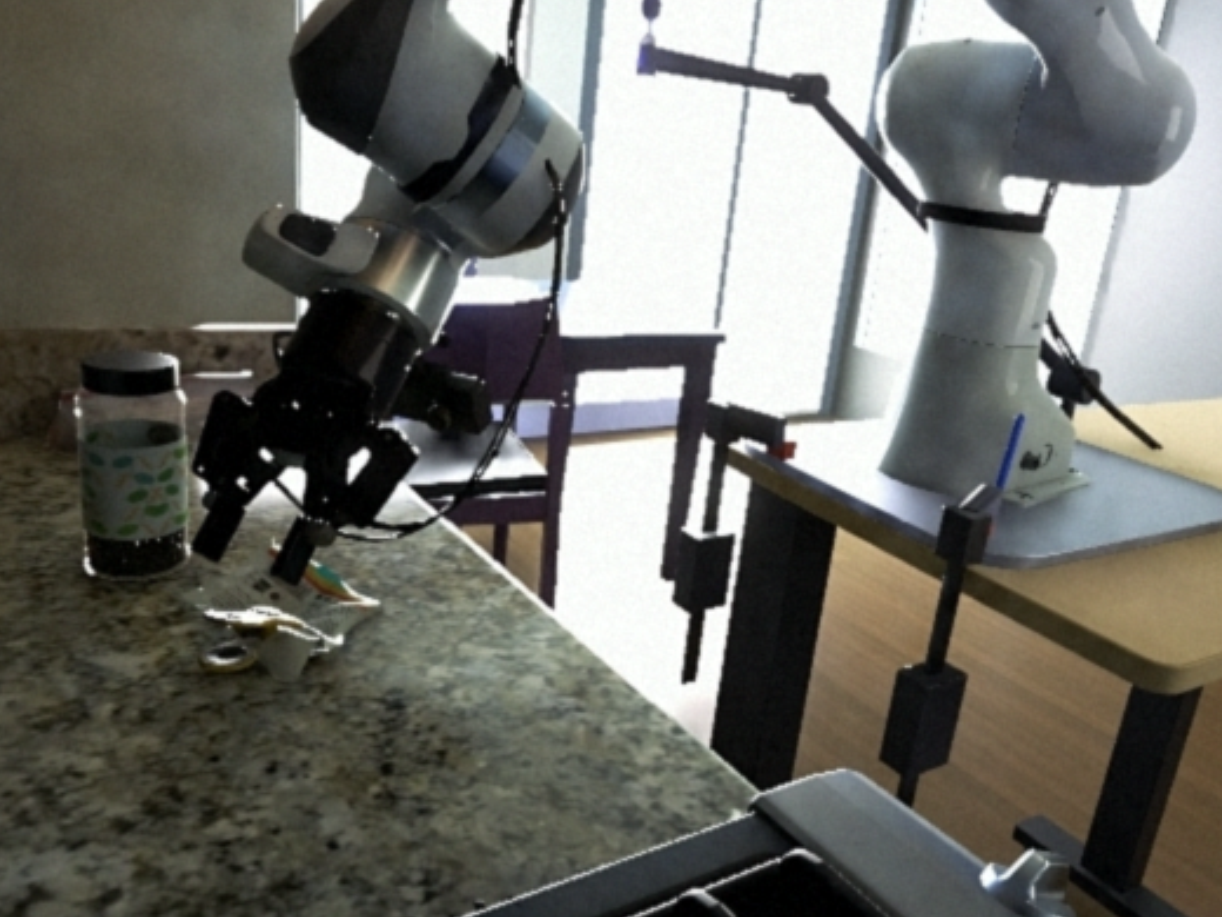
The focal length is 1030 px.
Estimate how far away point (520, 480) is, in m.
2.10
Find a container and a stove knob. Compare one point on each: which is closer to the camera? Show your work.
Container: pixel (142, 466), depth ≈ 68.2 cm
Stove knob: pixel (1028, 899), depth ≈ 46.3 cm
Compare the depths: 46.3 < 68.2
Answer: stove knob
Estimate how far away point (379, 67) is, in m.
0.55
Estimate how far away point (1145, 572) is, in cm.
82.1
